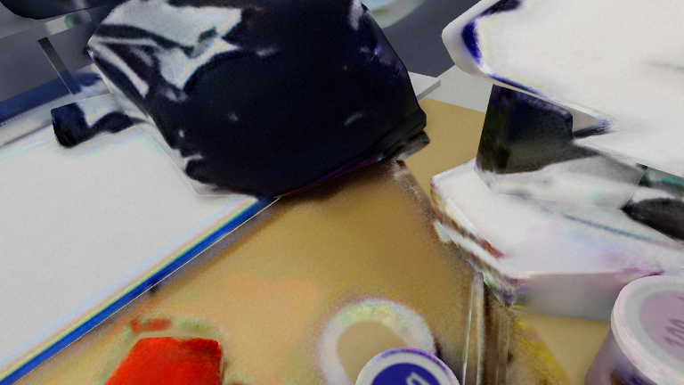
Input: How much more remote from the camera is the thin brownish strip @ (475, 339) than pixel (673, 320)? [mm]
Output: 92 mm
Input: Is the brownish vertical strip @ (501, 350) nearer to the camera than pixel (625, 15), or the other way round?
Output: Pixel (625, 15)
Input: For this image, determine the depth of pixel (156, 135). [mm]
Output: 530 mm
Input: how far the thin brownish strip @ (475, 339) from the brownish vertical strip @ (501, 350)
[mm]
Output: 17 mm
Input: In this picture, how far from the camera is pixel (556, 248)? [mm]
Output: 263 mm
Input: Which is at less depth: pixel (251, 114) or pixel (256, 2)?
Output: Pixel (251, 114)
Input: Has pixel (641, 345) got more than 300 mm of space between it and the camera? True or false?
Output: False
